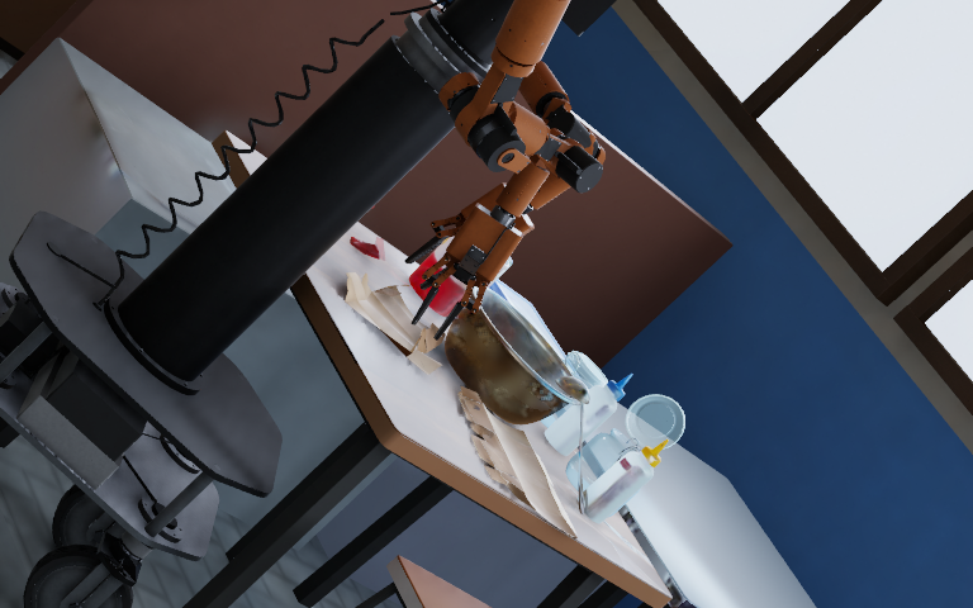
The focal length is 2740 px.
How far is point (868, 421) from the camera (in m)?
5.471
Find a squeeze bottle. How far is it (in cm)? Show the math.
Pixel: (608, 488)
Endpoints: (584, 514), (646, 460)
Size in pixels = √((646 - 584)² + (514 - 460)²) = 82 px
Real size ≈ 12.8 cm
Depth = focal length · real size / size in pixels = 2740 · 12.8 / 82 = 427.7 cm
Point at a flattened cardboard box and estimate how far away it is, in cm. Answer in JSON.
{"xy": [399, 323], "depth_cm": 423.6}
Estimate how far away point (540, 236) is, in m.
5.553
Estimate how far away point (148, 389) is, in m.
3.897
